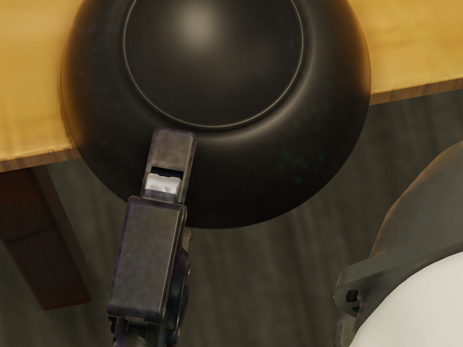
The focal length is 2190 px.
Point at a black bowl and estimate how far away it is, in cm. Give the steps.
Pixel: (273, 14)
Opposite edges: (73, 19), (361, 132)
Size in the image = sqrt((361 - 73)^2 + (132 - 19)^2) = 309 px
True size ≈ 16.5 cm
Distance = focal length * true size / size in the image = 2190 * 16.5 / 309 = 116.9 cm
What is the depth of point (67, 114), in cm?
118.7
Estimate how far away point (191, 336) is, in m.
1.903
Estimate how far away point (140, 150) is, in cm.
113.9
